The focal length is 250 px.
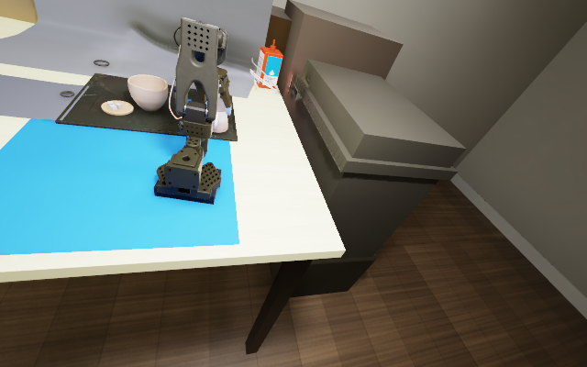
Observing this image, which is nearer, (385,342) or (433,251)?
(385,342)

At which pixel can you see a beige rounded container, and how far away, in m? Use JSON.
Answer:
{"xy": [149, 87], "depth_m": 0.618}

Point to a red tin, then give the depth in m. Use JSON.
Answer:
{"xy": [273, 55], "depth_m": 0.851}

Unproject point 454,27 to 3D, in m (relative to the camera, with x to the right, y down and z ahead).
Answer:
(0.931, -0.899, 1.438)

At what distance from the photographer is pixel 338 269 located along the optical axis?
40.33 inches

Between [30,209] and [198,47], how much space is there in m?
0.336

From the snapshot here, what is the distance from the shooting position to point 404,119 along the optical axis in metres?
0.731

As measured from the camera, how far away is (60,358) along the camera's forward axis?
782mm

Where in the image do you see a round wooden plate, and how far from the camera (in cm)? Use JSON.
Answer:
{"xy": [122, 111], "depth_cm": 57.3}

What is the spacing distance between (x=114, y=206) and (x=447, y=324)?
1518 mm

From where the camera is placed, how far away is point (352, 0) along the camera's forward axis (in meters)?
1.222

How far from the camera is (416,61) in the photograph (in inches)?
60.25

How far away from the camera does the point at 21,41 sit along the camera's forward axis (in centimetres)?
68.9

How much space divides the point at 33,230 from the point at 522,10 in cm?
230.5

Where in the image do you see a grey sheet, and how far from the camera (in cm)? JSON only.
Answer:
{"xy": [46, 104], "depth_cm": 52.9}

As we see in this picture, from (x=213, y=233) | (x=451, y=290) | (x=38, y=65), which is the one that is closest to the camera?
(x=213, y=233)

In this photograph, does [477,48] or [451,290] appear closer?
[451,290]

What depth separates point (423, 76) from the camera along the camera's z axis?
161.3 cm

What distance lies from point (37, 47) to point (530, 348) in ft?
7.775

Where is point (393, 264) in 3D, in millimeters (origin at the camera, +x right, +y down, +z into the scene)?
(577, 471, 1441)

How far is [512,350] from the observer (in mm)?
1247
